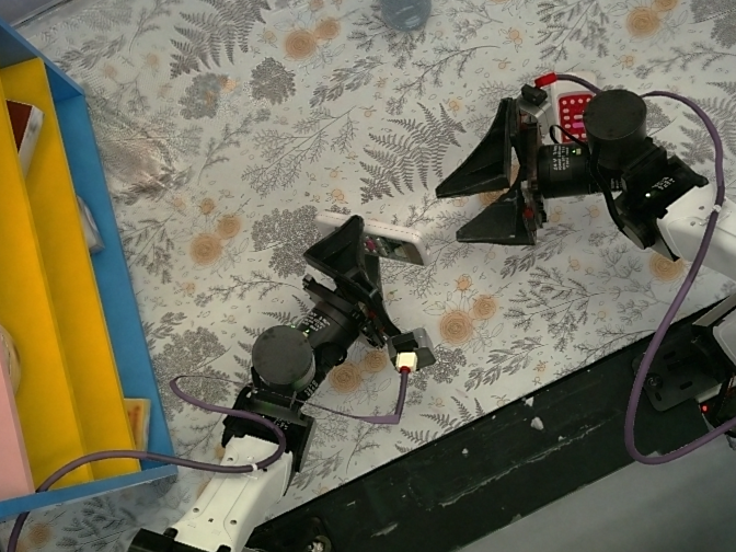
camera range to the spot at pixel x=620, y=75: 1.17 meters
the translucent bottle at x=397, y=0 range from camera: 1.11 meters
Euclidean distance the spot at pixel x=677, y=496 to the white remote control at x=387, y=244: 0.45 meters
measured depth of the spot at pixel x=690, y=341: 1.11 meters
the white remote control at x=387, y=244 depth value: 1.03 meters
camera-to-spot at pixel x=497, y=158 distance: 0.97 meters
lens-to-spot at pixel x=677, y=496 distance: 1.10 meters
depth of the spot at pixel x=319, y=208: 1.18 meters
